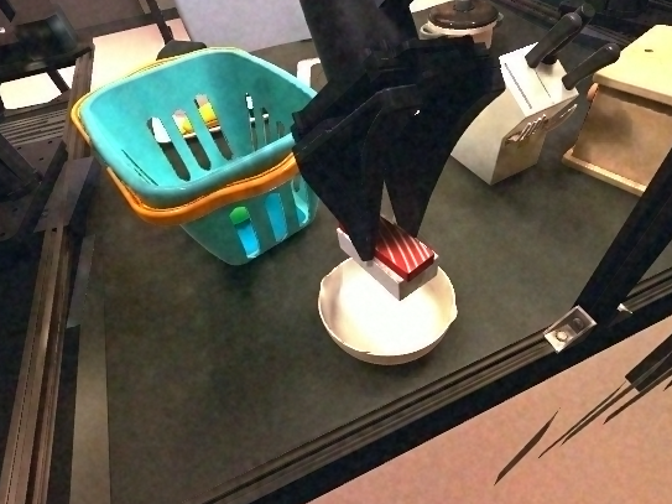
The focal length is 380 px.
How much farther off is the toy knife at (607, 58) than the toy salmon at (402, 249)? 6.5 cm
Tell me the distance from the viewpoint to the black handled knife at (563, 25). 31.6 cm
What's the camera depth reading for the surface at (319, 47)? 21.4 cm
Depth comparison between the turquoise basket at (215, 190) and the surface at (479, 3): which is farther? the surface at (479, 3)
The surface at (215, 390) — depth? 32.3 cm
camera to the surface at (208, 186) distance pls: 29.5 cm
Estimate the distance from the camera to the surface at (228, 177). 29.9 cm
